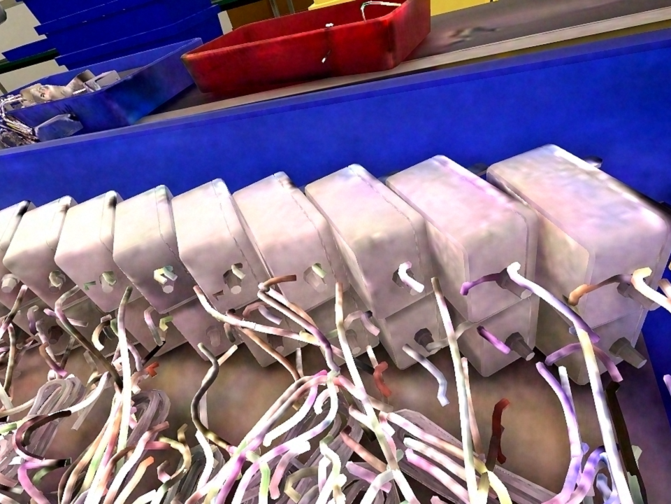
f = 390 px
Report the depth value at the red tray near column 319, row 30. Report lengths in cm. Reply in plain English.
It's 50.9 centimetres away.
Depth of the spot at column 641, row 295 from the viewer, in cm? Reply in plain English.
9.9 centimetres or so.
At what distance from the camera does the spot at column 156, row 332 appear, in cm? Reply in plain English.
Depth: 17.6 centimetres.
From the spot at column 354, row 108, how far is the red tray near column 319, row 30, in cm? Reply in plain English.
Around 41.3 centimetres.
